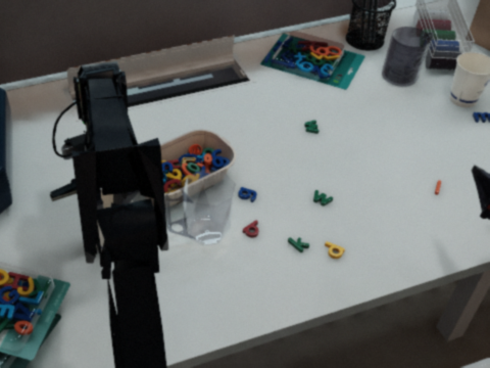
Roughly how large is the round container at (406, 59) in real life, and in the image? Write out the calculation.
Actual size ≈ 11.9 cm
Edge pixels: (395, 85), (415, 27)
Size in pixels = √((415 − 395)² + (85 − 27)²) = 61 px
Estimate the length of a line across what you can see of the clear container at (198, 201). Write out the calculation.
Actual size ≈ 11.5 cm
Edge pixels: (194, 241), (202, 168)
Size in pixels = √((202 − 194)² + (241 − 168)²) = 73 px
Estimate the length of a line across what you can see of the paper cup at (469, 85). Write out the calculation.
Actual size ≈ 10.6 cm
Edge pixels: (465, 107), (476, 52)
Size in pixels = √((476 − 465)² + (107 − 52)²) = 56 px
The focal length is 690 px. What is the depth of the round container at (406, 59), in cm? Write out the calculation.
Distance from the camera = focal length × actual size ÷ size in pixels = 690 × 11.9 ÷ 61 = 134.6 cm
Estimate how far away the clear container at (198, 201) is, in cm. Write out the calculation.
Distance from the camera = focal length × actual size ÷ size in pixels = 690 × 11.5 ÷ 73 = 108.7 cm
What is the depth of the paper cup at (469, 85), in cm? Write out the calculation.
Distance from the camera = focal length × actual size ÷ size in pixels = 690 × 10.6 ÷ 56 = 130.6 cm
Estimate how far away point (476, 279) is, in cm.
164.8
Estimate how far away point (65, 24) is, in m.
1.319
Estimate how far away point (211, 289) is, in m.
1.032
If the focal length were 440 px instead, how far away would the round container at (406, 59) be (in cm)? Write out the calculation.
Distance from the camera = focal length × actual size ÷ size in pixels = 440 × 11.9 ÷ 61 = 85.8 cm
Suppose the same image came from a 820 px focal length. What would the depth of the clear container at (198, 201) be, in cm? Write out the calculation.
Distance from the camera = focal length × actual size ÷ size in pixels = 820 × 11.5 ÷ 73 = 129.2 cm
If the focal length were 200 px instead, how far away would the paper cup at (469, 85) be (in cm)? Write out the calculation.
Distance from the camera = focal length × actual size ÷ size in pixels = 200 × 10.6 ÷ 56 = 37.9 cm
